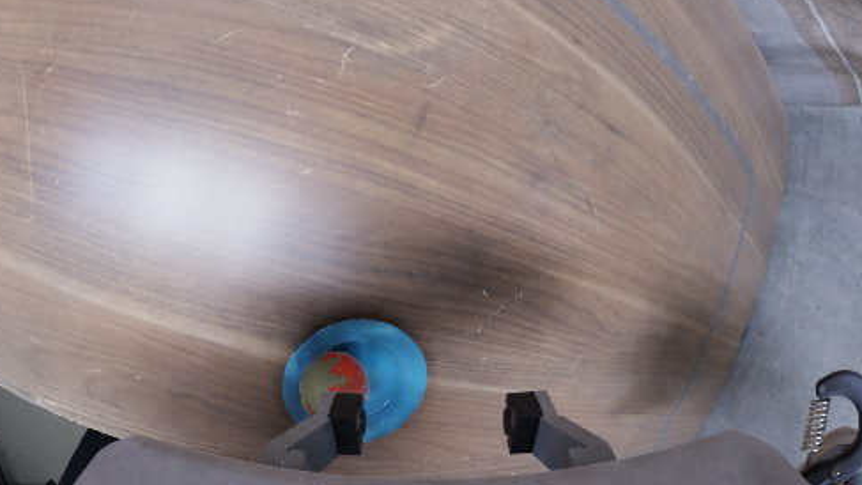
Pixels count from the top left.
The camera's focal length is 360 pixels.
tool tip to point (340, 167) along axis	10.2 cm
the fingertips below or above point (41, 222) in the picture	below
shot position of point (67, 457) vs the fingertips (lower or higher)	lower
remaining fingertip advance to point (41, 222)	2.8 cm
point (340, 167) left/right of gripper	left
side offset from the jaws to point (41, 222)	left by 24.3 cm
